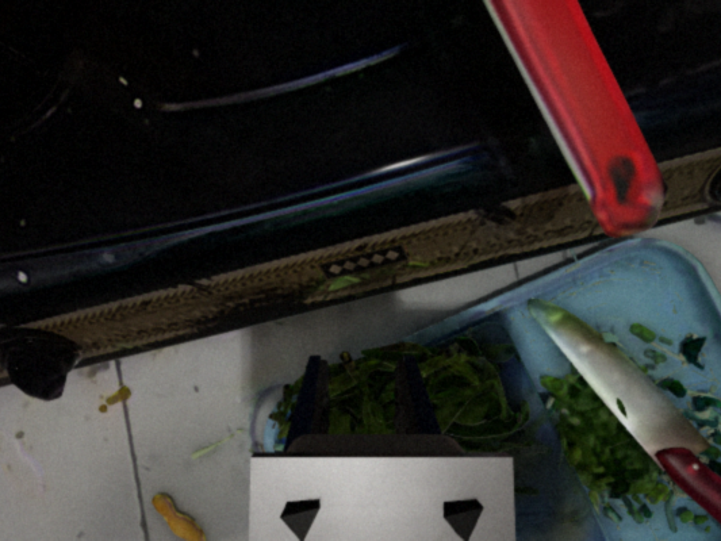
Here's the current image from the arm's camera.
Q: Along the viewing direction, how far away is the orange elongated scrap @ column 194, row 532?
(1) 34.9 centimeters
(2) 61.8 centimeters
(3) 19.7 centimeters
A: (1) 34.9 centimeters
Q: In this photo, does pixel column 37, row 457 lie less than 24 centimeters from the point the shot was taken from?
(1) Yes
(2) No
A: (2) No
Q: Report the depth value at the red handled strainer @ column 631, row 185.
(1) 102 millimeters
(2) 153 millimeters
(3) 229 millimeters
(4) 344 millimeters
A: (2) 153 millimeters
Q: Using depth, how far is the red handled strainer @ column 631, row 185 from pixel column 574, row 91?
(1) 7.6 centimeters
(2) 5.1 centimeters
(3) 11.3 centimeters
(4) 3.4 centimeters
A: (4) 3.4 centimeters
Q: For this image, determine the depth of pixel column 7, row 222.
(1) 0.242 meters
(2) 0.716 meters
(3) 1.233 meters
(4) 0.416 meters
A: (1) 0.242 meters
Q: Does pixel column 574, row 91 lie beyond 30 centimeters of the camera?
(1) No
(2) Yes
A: (1) No
